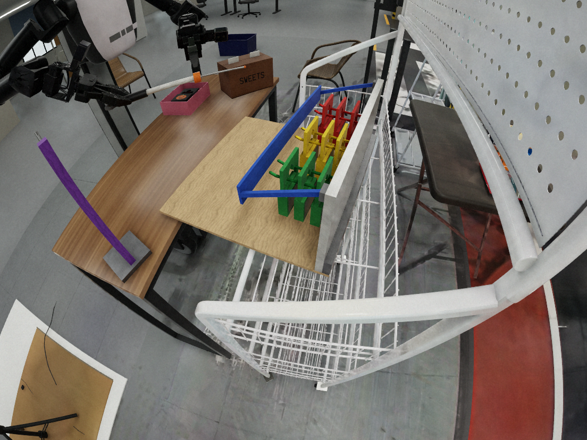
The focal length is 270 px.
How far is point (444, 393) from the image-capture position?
1030 millimetres

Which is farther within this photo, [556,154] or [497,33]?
[497,33]

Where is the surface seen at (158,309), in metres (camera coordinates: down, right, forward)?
(0.202, -0.314, 0.551)

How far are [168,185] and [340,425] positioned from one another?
120.8 cm

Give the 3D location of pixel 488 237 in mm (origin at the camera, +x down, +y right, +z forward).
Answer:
(118, 1406, 1606)

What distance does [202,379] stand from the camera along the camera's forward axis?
1120 millimetres

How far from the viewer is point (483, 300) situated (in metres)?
0.135

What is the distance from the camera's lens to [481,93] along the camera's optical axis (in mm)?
179

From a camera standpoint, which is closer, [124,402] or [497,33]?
[497,33]

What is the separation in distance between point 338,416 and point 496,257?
145.9cm

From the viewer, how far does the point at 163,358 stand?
3.830 ft

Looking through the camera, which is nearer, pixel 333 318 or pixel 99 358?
pixel 333 318

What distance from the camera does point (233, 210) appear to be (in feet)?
1.824

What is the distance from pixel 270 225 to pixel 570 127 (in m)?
0.493

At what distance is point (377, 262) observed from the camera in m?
1.512

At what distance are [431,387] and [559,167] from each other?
4.635ft

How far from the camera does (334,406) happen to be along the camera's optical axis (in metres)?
1.046
